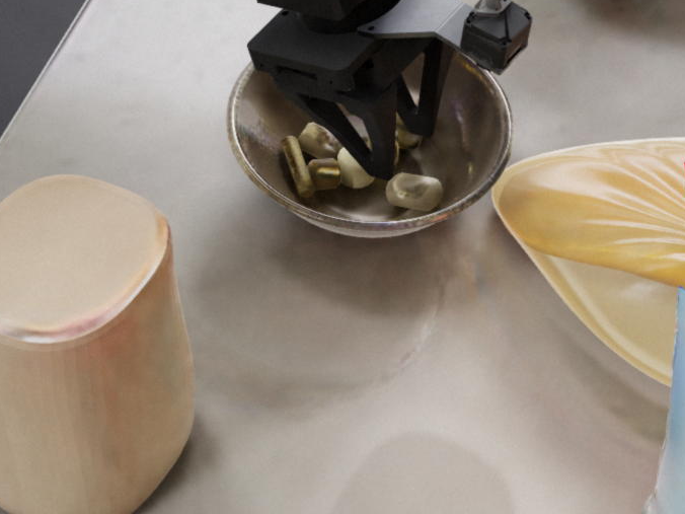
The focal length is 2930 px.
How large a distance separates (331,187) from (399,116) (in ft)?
0.170

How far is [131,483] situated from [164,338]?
0.088 metres

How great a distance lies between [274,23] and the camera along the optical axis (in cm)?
147.3

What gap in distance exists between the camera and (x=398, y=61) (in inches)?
57.43

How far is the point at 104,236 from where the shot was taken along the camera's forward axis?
1323mm

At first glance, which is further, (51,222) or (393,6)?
(393,6)

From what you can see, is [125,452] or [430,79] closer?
[125,452]

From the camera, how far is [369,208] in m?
1.547

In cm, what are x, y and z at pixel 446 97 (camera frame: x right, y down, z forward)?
(5.6, -8.5, 156.7)

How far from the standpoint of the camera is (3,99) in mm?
2273

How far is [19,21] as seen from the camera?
2327 millimetres

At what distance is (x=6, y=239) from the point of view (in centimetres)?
132.4

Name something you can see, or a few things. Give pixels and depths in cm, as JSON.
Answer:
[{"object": "white chunk", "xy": [425, 187], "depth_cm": 152.8}, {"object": "beige column", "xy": [31, 422], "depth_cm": 133.2}]

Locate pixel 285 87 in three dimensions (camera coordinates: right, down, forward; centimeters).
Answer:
(-2.9, -8.6, 148.3)

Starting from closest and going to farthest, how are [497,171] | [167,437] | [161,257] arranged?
[161,257] < [167,437] < [497,171]

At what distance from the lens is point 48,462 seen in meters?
1.358

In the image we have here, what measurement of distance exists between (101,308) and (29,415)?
68 mm

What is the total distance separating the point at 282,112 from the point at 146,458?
25.0cm
